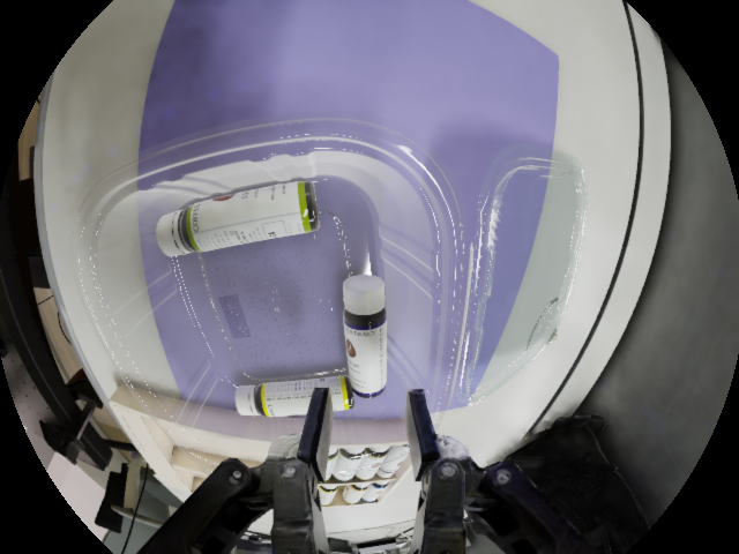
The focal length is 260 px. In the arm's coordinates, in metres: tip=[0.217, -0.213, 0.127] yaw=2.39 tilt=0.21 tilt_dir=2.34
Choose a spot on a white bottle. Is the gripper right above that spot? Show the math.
White bottle: at (371, 383)
Where the gripper would land: (356, 356)
Error right in the image ≈ 0.008 m
Error up in the image ≈ -0.021 m
Image right, in the arm's axes = (cos(yaw), sin(yaw)) = (cos(2.39), sin(2.39)) = (-0.731, 0.683)
Image up, in the arm's axes = (-sin(yaw), cos(yaw)) = (-0.683, -0.731)
Move = error right * image right + error up * image up = 0.008 * (-0.731, 0.683) + (-0.021) * (-0.683, -0.731) = (0.008, 0.021) m
Goal = tip + move = (0.217, -0.213) + (0.008, 0.021) = (0.225, -0.192) m
Length of the move = sqrt(0.008^2 + 0.021^2) = 0.022 m
Lined up (within 0.02 m)? 0.022 >= 0.02, so no
